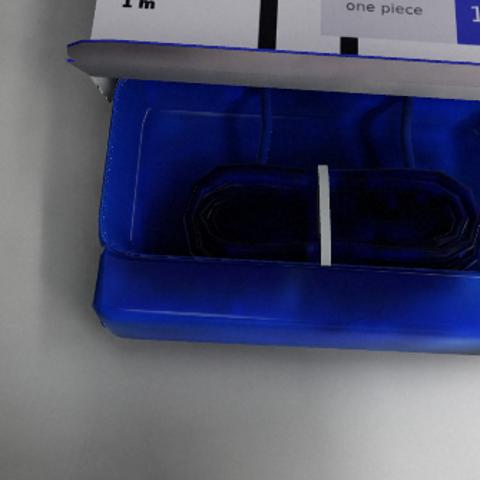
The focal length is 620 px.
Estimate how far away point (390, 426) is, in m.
0.143
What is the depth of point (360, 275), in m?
0.137
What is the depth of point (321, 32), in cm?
14.9
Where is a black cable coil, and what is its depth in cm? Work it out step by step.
Position in the image: (240, 201)
Opposite edges: (209, 171), (468, 186)
Apparent size = √((468 - 209)² + (186 - 171)²) = 259 px
Real size ≈ 6.1 cm
Distance from the camera = focal length · real size / apparent size = 620 · 6.1 / 259 = 14.6 cm
